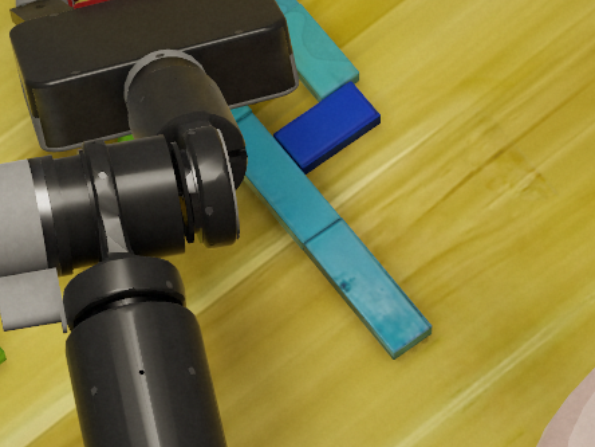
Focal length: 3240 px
What depth does the camera see the spot at 12,176 at, in m?
=> 1.55 m
Work out how far the long light blue block at 351,281 is from the camera's viewpoint. [m]
=> 1.89 m
Estimate how far from the lens the dark blue flat block at 341,124 is. [m]
=> 1.93 m
Camera-to-spot at 113,392 range, in m?
=> 1.50 m
Depth to the spot at 42,224, please. [m]
=> 1.55 m
What is the distance between the camera and the spot at 204,159, in m?
=> 1.56 m
Find the real distance, not the image one, between the dark blue flat block at 341,124 and the spot at 42,224. [m]
=> 0.42 m
What's the distance to the spot at 111,355 from the camera position, in m?
=> 1.51 m
